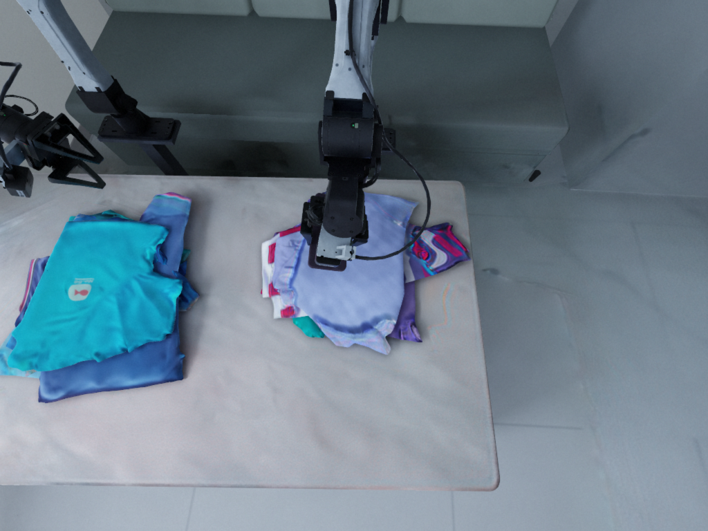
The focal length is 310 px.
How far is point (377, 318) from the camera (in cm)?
66.1
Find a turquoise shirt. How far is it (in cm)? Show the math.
Position in the image: (106, 291)
Opposite edges: (33, 295), (179, 295)
Size in the image = 179 - 33 = 146 px
Real size ~ 30.7 cm
Depth = focal length * real size / size in the image = 310 * 30.7 / 146 = 65.2 cm
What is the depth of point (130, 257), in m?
0.69
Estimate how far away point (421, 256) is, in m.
0.73
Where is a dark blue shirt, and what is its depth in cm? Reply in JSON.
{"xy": [152, 355], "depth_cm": 63.4}
